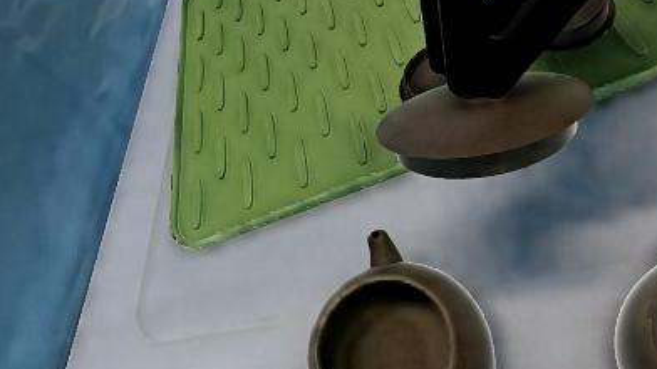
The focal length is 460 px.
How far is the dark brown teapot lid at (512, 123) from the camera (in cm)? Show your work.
True span ≈ 5.1 cm
Edge pixels: (380, 143), (586, 112)
Span in pixels = √((586 − 380)² + (143 − 112)²) = 208 px
Depth = focal length × true span ÷ span in pixels = 460 × 5.1 ÷ 208 = 11.3 cm
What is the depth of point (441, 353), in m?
0.207
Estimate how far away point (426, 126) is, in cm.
11.9
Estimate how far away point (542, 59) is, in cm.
26.1
